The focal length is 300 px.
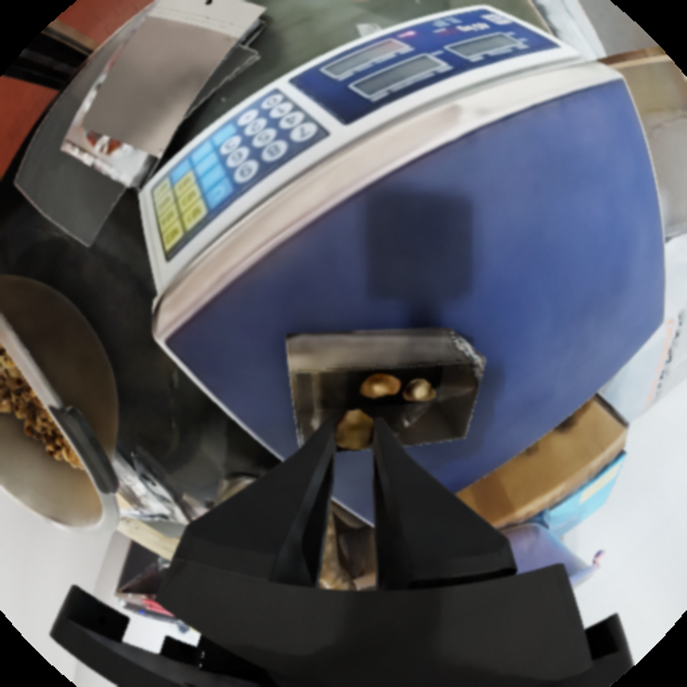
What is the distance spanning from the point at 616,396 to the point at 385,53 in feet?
2.247

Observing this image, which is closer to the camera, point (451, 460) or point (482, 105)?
point (482, 105)

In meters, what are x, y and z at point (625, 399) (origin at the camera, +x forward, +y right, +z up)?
(0.432, 0.608, -0.120)

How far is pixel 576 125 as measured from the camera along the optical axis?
0.306 feet

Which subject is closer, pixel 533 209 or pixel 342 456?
pixel 533 209

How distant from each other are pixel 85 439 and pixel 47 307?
0.115 meters

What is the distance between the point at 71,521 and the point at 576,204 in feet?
1.638

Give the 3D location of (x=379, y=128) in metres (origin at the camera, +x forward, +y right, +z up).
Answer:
(0.115, 0.017, 0.101)

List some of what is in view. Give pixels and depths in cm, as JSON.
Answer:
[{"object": "walnut", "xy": [357, 424], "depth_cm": 10.5}, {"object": "flat packet", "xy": [146, 93], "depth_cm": 13.6}, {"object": "metal bowl", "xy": [35, 320], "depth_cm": 12.9}, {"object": "weighing scale", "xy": [431, 207], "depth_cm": 11.1}]

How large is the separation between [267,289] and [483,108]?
12.9 centimetres

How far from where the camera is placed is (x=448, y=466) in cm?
18.4

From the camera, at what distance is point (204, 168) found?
0.140m

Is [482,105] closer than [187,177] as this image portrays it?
Yes

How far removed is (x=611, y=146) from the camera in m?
0.097

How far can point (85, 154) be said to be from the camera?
0.147 m

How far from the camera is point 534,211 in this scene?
114mm

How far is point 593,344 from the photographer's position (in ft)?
0.514

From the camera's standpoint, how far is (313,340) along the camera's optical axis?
12.3 cm
